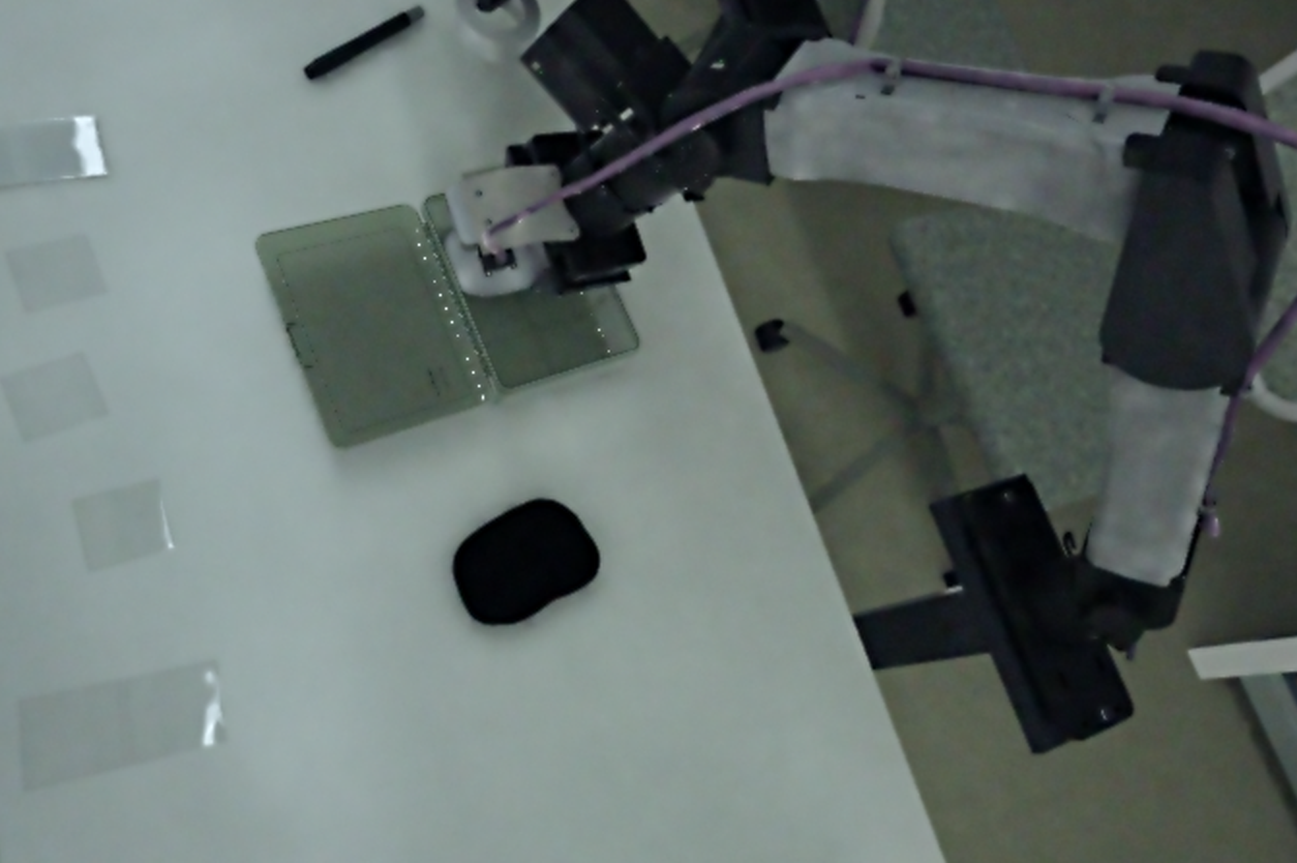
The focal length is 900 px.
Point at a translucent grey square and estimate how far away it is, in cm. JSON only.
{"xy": [49, 281], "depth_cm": 61.5}
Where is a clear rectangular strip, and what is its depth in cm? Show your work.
Position in the image: (146, 707)
Edge pixels: (111, 681), (129, 766)
Apparent span = sqrt((129 - 111)**2 + (766 - 681)**2) = 87 px
Physical span ~ 5.1 cm
Depth = focal length * physical span / apparent span = 900 * 5.1 / 87 = 52.8 cm
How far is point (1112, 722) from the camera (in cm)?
69.6
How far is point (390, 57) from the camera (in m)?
0.762
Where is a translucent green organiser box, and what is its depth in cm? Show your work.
Position in the image: (374, 308)
Edge pixels: (422, 204), (479, 408)
Apparent span = sqrt((479 - 422)**2 + (408 - 204)**2) = 212 px
Physical span ~ 16.1 cm
Depth = focal length * physical span / apparent span = 900 * 16.1 / 212 = 68.3 cm
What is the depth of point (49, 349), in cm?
60.3
